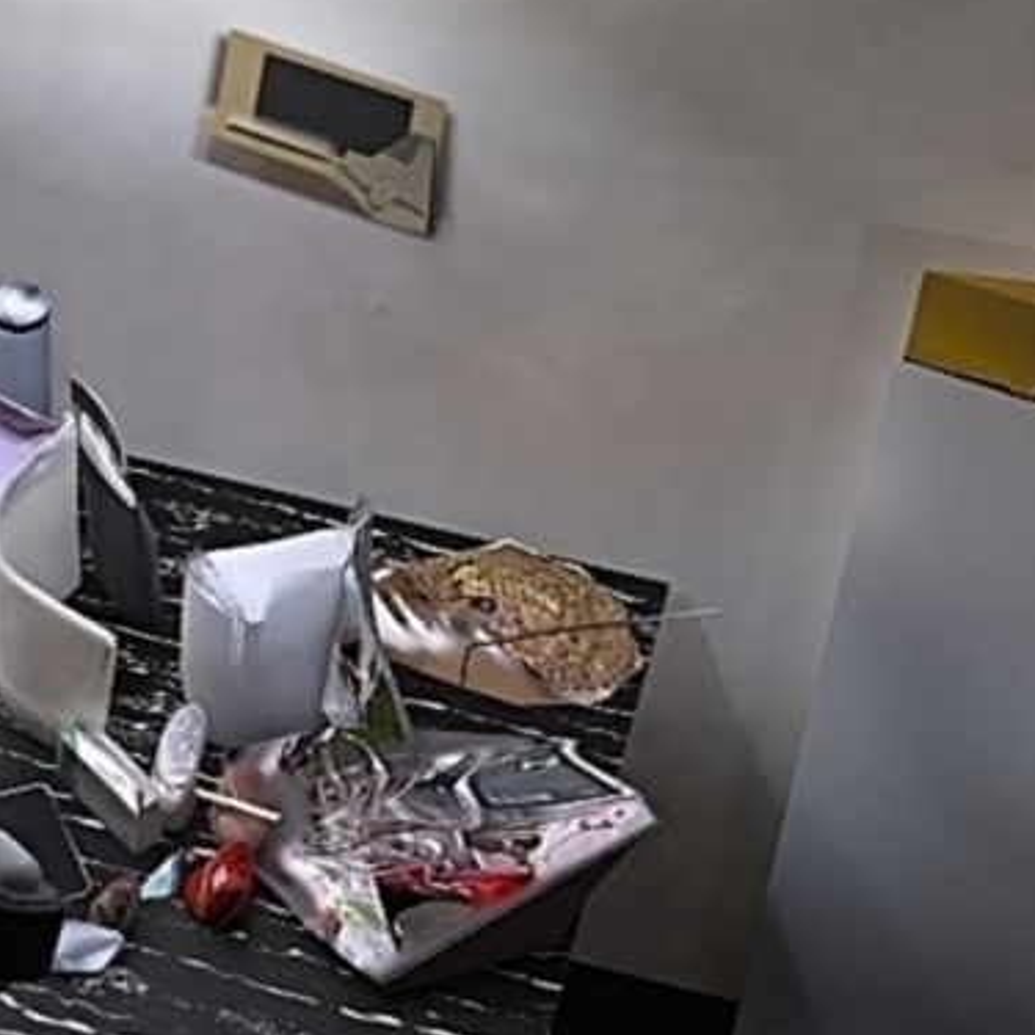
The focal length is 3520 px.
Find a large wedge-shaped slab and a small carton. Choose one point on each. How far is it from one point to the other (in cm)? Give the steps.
Large wedge-shaped slab: pixel (459, 873), depth ≈ 335.8 cm
Small carton: pixel (114, 782), depth ≈ 341.8 cm
Gap in the image plane ≈ 34.3 cm
Depth gap = 341.8 - 335.8 = 6.0 cm
Straight-line distance = √(gap in the image plane² + depth gap²) = √(34.3² + 6.0²) = 34.8 cm
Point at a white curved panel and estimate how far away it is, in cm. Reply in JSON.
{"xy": [26, 523], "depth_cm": 353.2}
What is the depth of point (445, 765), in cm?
342.6
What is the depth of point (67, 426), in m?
3.518
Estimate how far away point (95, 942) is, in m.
3.364
